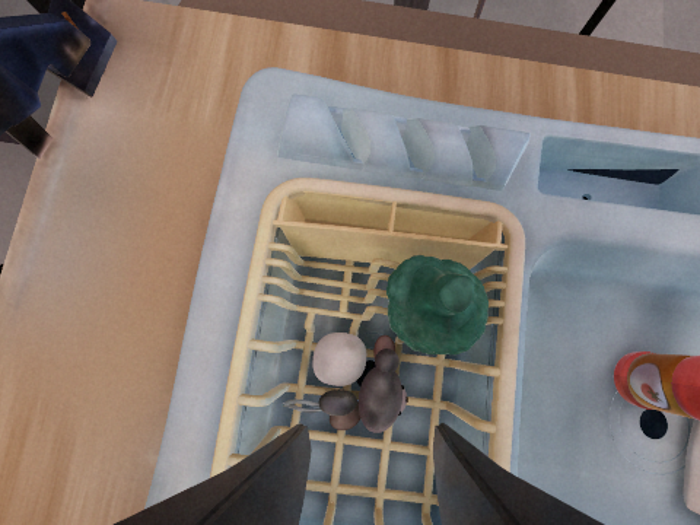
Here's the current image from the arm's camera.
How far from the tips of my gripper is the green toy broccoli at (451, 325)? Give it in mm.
83 millimeters
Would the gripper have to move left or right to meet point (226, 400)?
left
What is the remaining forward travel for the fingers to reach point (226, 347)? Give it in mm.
75 millimeters
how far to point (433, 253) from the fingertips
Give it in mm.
124 millimeters
